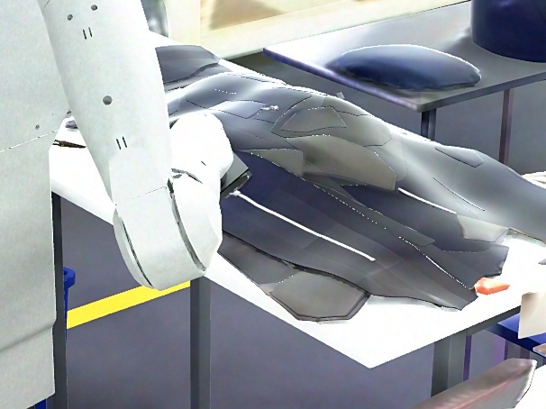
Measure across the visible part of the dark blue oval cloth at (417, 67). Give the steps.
Actual size ≈ 32.9 cm
Opposite edges: (341, 67), (474, 67)
Size in pixels = 474 − 341 = 133 px
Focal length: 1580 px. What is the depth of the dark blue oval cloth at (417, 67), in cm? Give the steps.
Depth = focal length × actual size / size in pixels = 1580 × 32.9 / 133 = 390.8 cm
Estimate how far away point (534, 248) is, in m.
2.402
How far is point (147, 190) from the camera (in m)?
1.723
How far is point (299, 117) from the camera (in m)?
2.590
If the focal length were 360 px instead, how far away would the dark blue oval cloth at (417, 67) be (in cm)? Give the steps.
Depth = focal length × actual size / size in pixels = 360 × 32.9 / 133 = 89.1 cm
